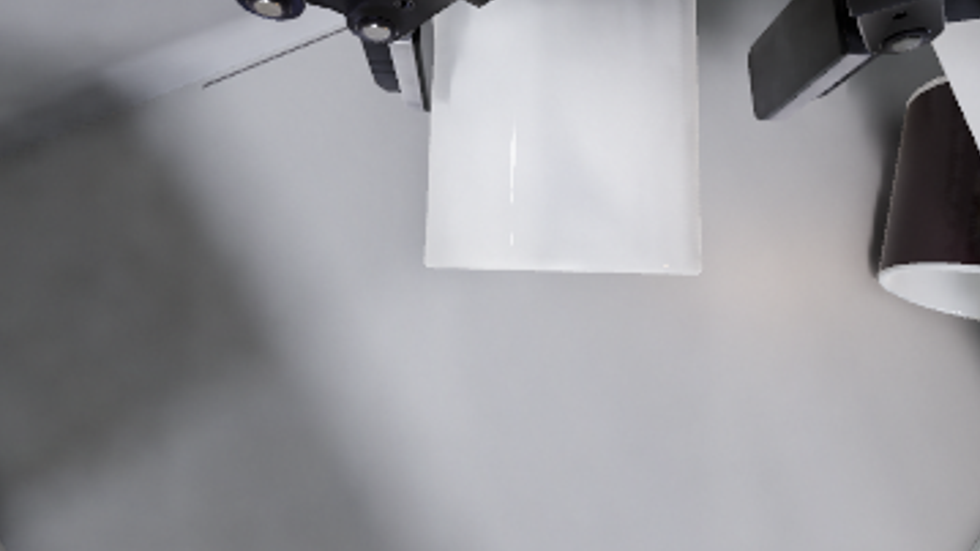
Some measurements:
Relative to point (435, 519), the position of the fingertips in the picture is higher.
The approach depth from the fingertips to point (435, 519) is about 6 cm.
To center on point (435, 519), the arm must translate left.
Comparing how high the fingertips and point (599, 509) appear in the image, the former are higher.
